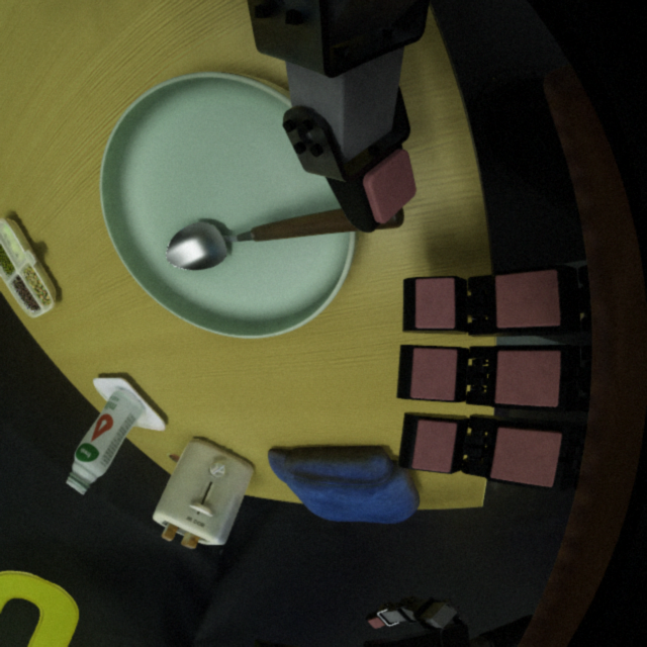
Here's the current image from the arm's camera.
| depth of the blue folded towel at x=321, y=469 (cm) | 40 |
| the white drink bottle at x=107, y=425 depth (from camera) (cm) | 43 |
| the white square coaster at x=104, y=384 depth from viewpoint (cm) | 49 |
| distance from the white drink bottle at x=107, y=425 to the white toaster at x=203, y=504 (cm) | 20 |
